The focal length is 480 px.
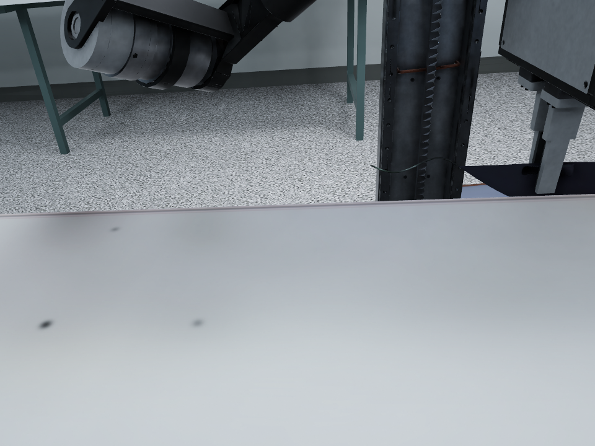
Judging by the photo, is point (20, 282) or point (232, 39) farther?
point (232, 39)

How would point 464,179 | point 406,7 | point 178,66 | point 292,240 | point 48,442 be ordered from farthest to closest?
point 464,179 → point 406,7 → point 178,66 → point 292,240 → point 48,442

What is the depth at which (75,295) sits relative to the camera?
21.8 centimetres

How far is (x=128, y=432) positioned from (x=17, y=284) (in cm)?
11.7

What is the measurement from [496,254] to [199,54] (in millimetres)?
284

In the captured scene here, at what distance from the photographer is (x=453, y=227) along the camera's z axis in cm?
25.6

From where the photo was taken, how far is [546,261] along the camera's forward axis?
0.227 meters

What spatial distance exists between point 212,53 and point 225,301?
278 millimetres

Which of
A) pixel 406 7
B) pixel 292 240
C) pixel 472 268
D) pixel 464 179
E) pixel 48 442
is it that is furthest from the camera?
pixel 464 179

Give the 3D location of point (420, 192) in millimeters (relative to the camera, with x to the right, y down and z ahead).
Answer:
(212, -52, 851)

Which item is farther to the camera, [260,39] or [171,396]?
[260,39]

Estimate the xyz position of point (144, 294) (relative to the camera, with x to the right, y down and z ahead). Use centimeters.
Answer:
(-7.0, 3.3, 21.7)

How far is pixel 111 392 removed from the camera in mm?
169

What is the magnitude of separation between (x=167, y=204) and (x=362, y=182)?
0.905 m

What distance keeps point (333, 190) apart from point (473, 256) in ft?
6.469

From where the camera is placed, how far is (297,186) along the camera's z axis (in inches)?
88.65

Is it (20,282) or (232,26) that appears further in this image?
(232,26)

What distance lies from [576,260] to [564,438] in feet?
0.332

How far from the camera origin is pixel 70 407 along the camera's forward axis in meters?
0.164

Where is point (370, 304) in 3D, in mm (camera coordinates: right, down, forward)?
(31, 34, 205)

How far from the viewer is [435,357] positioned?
0.587ft

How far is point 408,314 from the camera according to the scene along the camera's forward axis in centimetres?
19.9

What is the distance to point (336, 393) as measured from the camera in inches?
6.54
